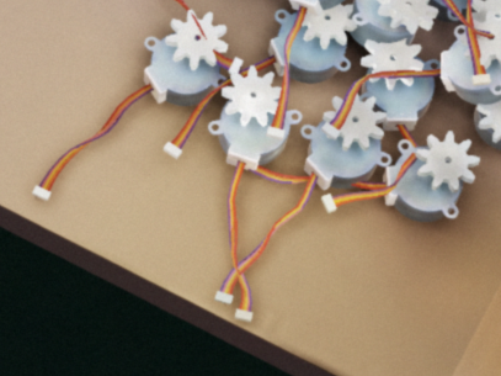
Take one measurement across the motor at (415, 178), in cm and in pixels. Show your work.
Actual span ≈ 4.3 cm
Edges: (398, 210), (438, 140)
Span in the image = √((438 - 398)² + (210 - 140)²) = 81 px
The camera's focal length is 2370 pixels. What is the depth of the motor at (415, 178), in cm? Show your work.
Depth = focal length · actual span / span in the image = 2370 · 4.3 / 81 = 125.8 cm
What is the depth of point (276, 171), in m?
1.261
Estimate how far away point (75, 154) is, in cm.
126.0
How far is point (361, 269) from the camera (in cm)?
124.2
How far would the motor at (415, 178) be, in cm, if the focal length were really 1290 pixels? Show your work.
Depth = focal length · actual span / span in the image = 1290 · 4.3 / 81 = 68.5 cm
